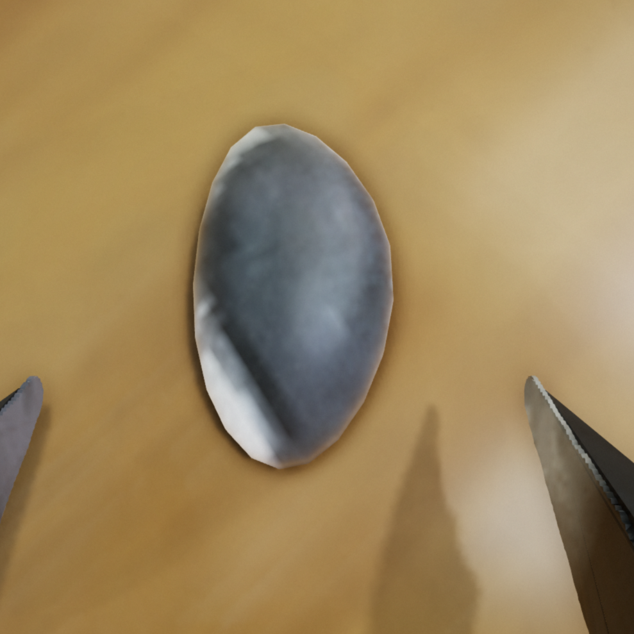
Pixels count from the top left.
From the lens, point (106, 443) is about 13.7 cm away.
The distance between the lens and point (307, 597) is 12.9 cm.
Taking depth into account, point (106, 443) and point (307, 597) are 4.8 cm apart.
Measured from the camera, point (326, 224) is 12.3 cm away.
